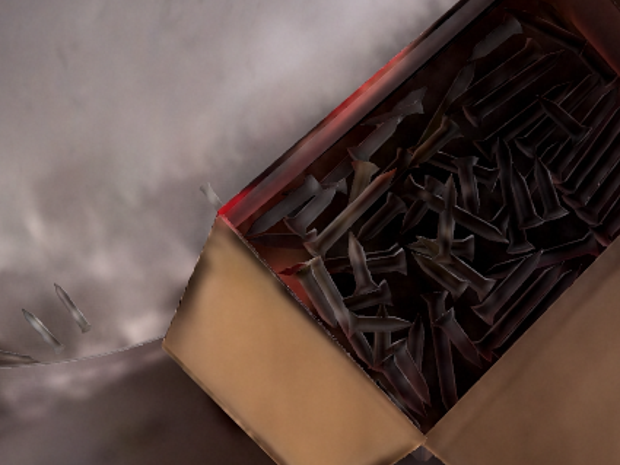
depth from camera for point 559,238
64.1 centimetres
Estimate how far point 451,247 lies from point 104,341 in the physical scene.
7.1 centimetres
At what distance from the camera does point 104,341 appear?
64.6 centimetres
